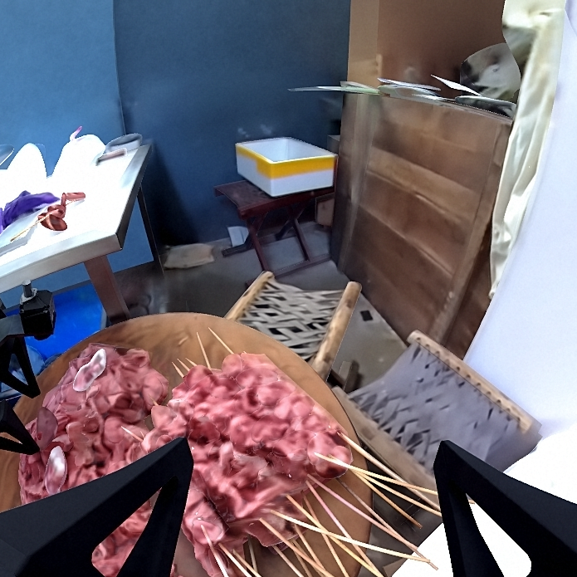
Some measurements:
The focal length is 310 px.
Next target the meat skewer at pixel (202, 530): what gripper-frame move gets the fingertips there in cm?
left 8.3 cm; down 13.1 cm; forward 4.0 cm
the move, not forward, that aims the claw at the point at (362, 491) in cm?
right 4.4 cm; down 16.2 cm
tcp to the point at (362, 491) along the approach axis, how far
(Unit: cm)
10.9 cm
